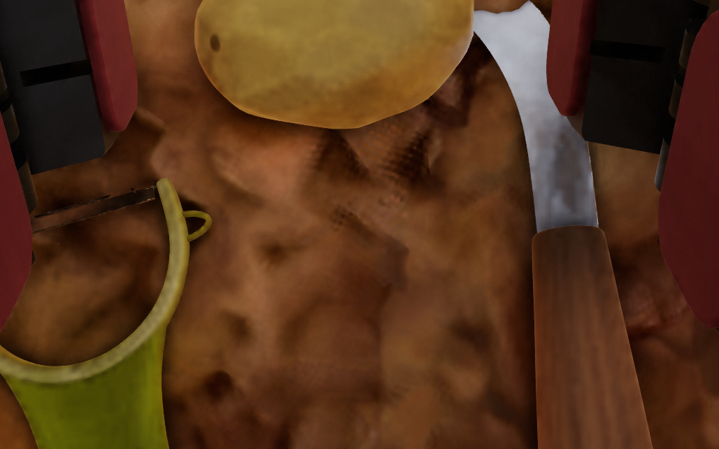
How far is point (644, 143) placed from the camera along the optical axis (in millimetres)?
132

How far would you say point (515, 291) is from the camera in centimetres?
18.5

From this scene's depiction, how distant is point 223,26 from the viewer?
150 millimetres

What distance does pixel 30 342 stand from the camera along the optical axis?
16.3cm

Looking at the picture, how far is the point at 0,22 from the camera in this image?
0.115 meters

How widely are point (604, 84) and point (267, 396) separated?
105 millimetres

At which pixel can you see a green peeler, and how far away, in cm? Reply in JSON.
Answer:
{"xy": [71, 415], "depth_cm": 14.8}

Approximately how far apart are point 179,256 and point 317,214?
0.037 m

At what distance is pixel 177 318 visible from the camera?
160mm

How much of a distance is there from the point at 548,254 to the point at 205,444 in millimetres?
98

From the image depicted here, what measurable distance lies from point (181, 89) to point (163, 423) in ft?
0.279

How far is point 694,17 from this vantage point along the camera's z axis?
0.118 m

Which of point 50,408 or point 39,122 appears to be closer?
point 39,122

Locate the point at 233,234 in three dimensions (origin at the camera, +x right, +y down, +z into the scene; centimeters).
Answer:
(-3.2, 0.3, 16.5)

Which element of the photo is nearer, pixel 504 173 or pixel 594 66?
pixel 594 66

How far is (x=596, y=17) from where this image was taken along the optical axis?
0.128 meters

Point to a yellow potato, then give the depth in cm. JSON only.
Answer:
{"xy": [280, 18], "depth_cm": 14.5}

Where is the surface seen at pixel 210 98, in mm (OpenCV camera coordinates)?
(-40, -33, 174)

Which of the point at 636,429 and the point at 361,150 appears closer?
the point at 636,429
